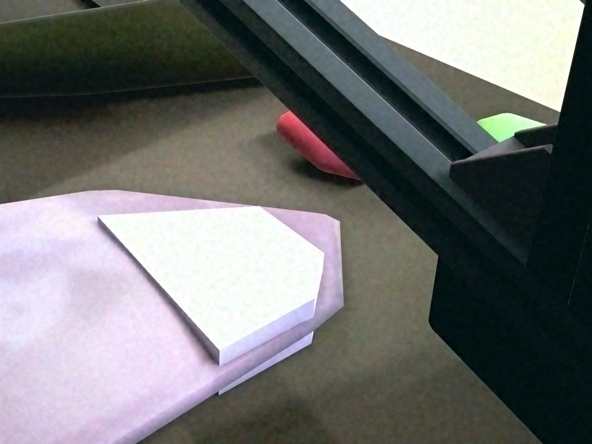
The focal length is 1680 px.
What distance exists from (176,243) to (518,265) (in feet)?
0.875

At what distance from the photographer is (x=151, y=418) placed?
552mm

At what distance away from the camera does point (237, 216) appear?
60.3 cm

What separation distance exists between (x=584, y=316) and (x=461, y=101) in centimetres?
36.1

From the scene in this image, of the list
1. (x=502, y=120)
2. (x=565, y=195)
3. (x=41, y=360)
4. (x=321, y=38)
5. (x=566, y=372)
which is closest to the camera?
(x=565, y=195)

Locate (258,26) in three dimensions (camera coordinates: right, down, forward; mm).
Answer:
(-9, -46, 392)

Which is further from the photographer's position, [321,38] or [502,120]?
[502,120]

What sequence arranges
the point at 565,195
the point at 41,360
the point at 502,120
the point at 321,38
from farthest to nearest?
the point at 502,120 → the point at 41,360 → the point at 321,38 → the point at 565,195

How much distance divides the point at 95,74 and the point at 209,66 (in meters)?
0.045

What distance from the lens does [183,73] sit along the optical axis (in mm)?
670

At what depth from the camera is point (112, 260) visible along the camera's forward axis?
58.8 centimetres

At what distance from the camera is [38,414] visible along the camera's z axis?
0.545 meters

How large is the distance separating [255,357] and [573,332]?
0.821ft

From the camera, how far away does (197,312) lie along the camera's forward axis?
1.874 ft

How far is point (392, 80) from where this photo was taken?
377mm

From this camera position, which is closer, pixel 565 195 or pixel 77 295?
pixel 565 195

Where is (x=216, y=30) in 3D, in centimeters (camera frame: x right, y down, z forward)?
(-1.9, -4.7, 41.1)

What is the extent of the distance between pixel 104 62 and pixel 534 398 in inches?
13.41

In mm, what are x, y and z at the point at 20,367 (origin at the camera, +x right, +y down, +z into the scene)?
(-91, 48, 555)

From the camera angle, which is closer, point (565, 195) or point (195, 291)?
point (565, 195)

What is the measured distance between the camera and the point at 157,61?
0.664m

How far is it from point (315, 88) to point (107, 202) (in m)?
0.244

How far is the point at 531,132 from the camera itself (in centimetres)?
35.5
